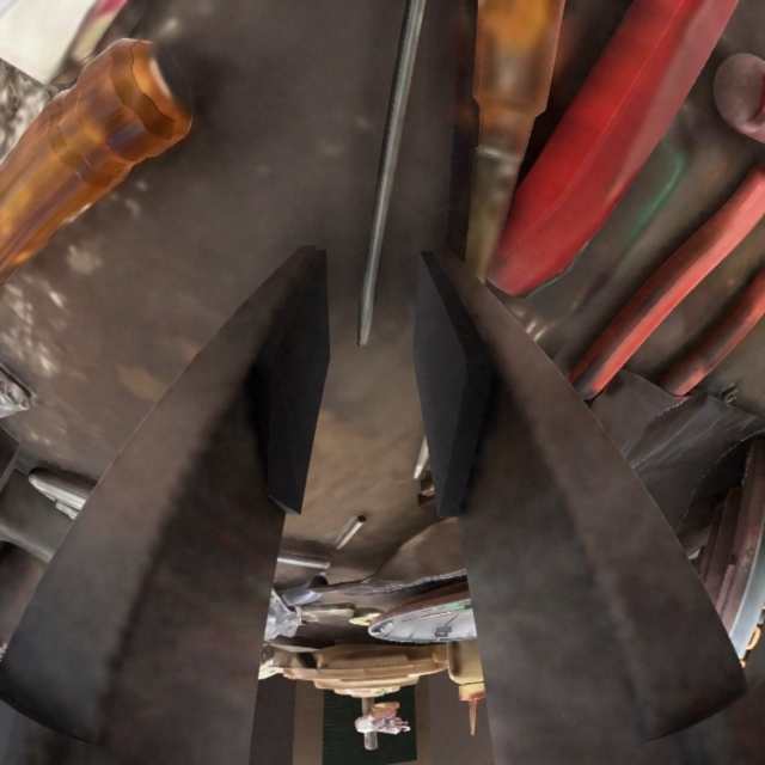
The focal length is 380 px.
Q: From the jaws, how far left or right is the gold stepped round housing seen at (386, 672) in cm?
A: 0.7 cm to the right
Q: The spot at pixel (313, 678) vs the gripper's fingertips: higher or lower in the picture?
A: Lower
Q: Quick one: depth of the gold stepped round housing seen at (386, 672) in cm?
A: 31.8 cm
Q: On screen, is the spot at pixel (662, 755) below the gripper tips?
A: Yes
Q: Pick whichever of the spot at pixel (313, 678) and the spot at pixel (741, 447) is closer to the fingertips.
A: The spot at pixel (741, 447)
